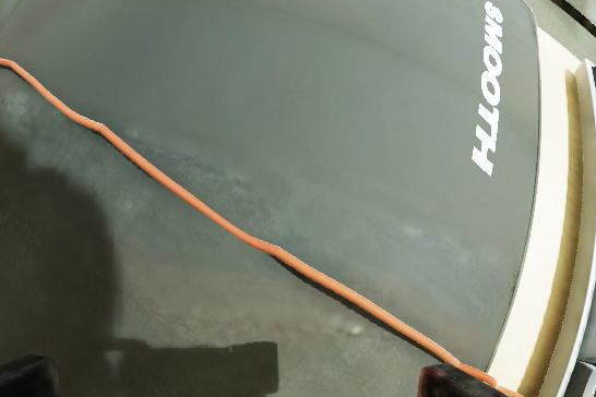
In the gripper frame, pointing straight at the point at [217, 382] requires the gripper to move down.
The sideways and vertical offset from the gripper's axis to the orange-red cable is 5.8 centimeters to the right and 0.8 centimeters up.
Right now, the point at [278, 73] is 12.7 centimeters from the gripper tips.
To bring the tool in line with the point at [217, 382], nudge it left.
